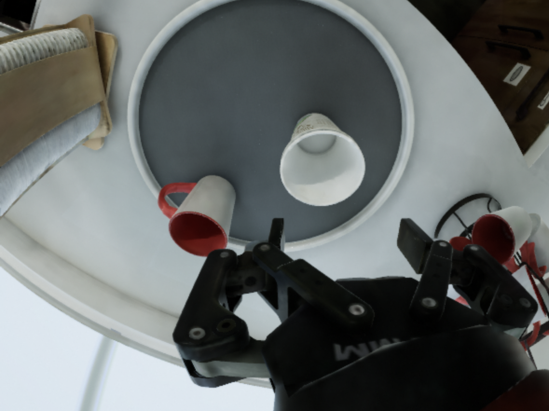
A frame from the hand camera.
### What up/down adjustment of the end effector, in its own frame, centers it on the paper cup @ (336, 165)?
1.2 cm up

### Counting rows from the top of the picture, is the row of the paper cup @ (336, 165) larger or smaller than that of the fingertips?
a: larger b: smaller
b

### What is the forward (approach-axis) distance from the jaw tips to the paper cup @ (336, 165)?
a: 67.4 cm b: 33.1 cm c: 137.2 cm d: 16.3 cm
d

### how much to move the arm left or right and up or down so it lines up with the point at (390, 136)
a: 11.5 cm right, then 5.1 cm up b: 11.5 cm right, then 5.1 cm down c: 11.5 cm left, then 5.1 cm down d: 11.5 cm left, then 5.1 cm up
a

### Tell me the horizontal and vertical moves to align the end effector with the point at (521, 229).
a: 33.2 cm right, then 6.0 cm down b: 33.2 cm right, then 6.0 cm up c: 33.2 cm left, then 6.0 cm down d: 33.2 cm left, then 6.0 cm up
a

